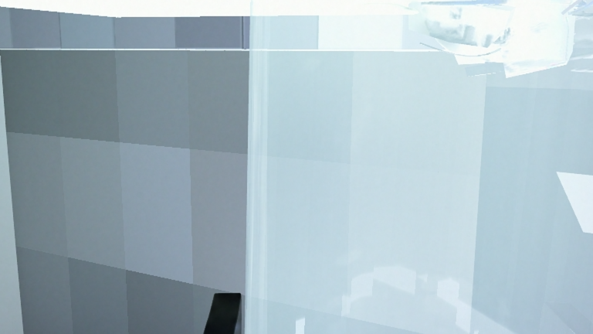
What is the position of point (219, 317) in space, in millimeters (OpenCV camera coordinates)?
(-18, 35, 136)

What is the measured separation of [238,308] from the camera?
142 mm

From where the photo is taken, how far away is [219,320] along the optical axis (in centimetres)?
13.5

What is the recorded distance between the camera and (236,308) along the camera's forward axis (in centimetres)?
14.1

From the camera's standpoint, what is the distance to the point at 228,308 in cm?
14.1

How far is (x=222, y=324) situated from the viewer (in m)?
0.133

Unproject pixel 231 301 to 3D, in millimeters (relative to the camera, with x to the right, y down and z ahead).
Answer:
(-16, 33, 145)

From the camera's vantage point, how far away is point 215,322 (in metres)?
0.134

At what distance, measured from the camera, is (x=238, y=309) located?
14.1 cm

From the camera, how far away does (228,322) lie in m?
0.133

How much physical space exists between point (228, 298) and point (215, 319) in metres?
0.012

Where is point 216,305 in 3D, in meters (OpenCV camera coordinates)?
(-0.020, 0.034, 0.143)

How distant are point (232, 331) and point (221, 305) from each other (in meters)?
0.015

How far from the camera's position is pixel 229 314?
0.138 meters
